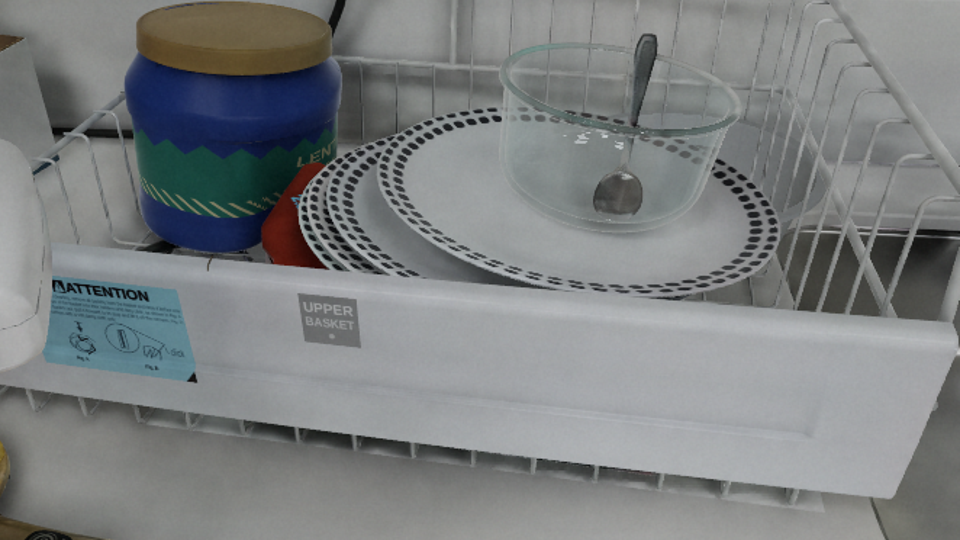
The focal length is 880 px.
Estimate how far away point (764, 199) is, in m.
0.59
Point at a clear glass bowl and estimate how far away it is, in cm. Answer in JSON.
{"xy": [579, 163], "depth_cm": 52.6}
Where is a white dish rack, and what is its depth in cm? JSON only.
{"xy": [801, 375], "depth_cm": 40.4}
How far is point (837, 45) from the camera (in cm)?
76.9
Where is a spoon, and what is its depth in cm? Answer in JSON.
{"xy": [640, 86], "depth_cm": 60.3}
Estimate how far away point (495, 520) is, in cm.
48.3
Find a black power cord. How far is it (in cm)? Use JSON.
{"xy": [335, 13], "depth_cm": 78.5}
